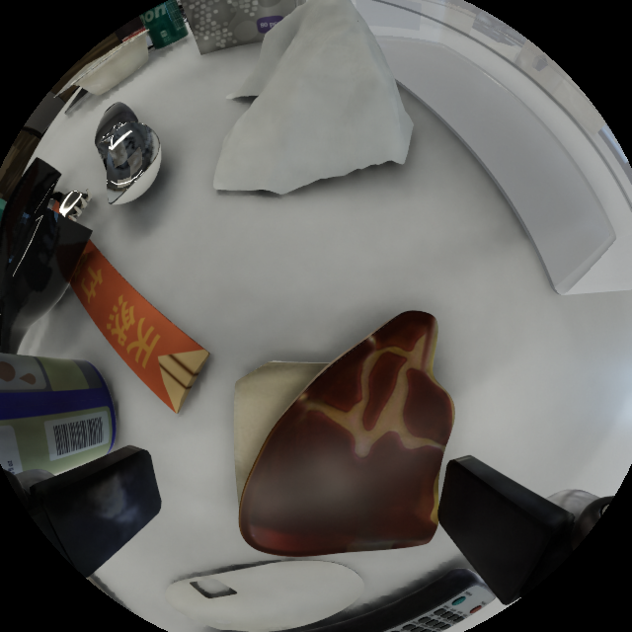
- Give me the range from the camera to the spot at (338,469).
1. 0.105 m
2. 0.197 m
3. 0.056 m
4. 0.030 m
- 3
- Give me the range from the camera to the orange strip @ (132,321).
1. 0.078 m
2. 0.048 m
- 1
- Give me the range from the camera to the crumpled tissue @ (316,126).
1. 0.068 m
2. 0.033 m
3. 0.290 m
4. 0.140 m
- 1
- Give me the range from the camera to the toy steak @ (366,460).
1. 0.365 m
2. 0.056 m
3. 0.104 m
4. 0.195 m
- 2
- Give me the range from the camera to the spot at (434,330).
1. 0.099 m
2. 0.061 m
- 2
